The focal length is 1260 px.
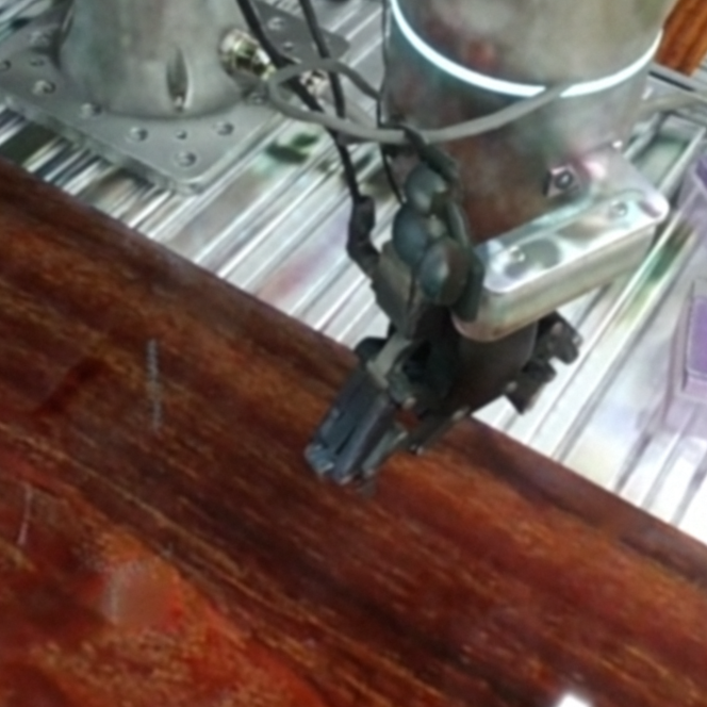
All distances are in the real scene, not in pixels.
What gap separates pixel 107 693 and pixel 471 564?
0.22m

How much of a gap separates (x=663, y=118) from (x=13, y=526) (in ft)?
2.08

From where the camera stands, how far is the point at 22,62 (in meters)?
0.99

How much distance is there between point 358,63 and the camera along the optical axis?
1.07m

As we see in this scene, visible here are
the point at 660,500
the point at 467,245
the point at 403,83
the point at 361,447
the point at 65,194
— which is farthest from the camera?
the point at 65,194

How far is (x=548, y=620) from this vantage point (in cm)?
71.8

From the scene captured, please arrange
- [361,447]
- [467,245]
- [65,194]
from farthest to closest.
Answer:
[65,194], [361,447], [467,245]

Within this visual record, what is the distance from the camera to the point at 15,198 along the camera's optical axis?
0.91 m

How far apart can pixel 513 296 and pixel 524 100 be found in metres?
0.07

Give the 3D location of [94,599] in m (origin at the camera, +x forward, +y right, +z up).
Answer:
(0.704, -0.143, -0.136)

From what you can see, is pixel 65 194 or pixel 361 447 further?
pixel 65 194

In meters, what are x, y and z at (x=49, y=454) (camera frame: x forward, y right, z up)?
(0.766, -0.183, -0.060)

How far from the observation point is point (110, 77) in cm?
94.2

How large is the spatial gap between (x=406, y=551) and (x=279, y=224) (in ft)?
0.94

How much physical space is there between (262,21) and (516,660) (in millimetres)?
591

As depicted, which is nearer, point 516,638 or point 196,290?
point 516,638

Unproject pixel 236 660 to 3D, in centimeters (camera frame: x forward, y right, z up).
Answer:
(68.7, -6.3, -16.6)

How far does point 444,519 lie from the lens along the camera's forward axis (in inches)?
29.81

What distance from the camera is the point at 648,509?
775 millimetres

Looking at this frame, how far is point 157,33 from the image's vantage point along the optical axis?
918mm

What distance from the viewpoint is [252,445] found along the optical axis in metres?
0.78

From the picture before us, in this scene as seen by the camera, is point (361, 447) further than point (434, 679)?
No

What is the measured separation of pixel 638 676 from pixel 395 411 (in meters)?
0.22
